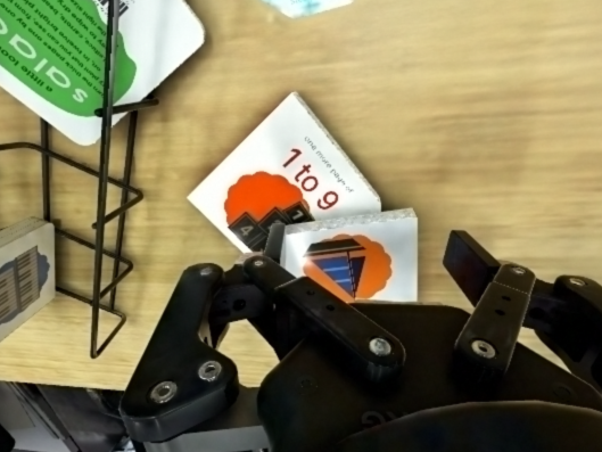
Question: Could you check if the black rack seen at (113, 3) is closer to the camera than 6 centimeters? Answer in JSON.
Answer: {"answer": false}

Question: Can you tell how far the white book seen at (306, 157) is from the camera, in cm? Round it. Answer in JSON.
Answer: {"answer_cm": 18}

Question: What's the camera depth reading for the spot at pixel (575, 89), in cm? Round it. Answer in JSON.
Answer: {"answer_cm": 15}

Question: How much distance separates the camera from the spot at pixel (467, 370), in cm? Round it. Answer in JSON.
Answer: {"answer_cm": 7}

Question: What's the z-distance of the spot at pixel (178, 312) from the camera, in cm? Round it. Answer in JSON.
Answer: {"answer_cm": 9}

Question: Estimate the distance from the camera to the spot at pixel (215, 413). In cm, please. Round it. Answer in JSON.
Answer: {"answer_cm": 7}

